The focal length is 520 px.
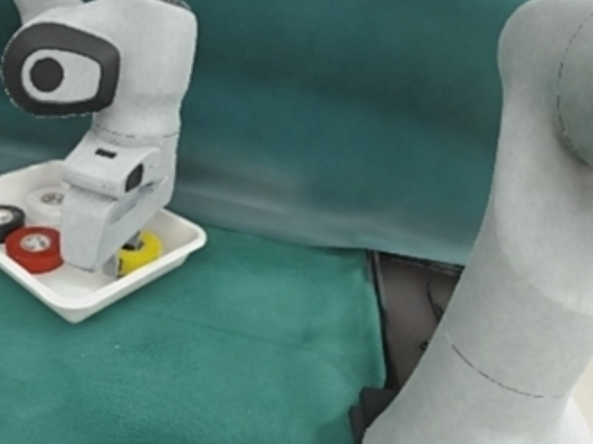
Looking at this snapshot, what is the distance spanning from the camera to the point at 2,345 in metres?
0.424

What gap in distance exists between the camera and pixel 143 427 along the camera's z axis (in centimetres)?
38.9

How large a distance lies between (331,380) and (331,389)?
0.042 feet

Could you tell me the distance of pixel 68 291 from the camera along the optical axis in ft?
1.689

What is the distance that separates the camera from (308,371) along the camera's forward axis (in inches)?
19.62

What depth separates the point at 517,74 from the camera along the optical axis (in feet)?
0.979

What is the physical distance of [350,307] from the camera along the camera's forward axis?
0.610 meters

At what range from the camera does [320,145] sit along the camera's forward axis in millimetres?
704

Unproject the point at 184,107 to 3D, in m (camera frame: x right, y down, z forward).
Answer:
(-0.153, -0.157, 0.692)

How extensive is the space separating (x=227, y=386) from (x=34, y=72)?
1.074ft

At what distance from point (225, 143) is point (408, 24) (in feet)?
0.959

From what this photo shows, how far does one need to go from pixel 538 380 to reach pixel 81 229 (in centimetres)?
38.6

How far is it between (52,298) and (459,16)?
0.576 meters

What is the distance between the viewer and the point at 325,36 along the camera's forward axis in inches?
25.24

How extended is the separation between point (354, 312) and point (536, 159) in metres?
0.350

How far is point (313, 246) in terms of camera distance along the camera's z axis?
73.7cm

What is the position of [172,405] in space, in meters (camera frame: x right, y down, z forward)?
(-0.108, 0.156, 0.418)

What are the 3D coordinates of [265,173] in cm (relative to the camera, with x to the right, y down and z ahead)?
(-4.4, -6.8, 72.6)
